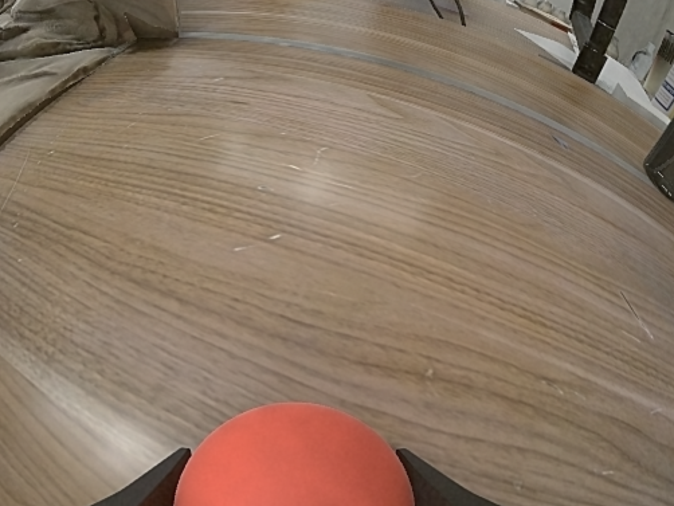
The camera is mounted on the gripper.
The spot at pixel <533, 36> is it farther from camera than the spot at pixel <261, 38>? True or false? True.
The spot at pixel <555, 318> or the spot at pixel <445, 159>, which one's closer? The spot at pixel <555, 318>.
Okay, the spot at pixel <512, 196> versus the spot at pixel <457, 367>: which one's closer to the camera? The spot at pixel <457, 367>.
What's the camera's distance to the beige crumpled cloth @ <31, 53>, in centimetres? 24.1 cm.
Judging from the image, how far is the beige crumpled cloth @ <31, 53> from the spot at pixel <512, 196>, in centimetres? 45.1 cm.
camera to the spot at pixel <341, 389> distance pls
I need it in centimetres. 13.2 cm.
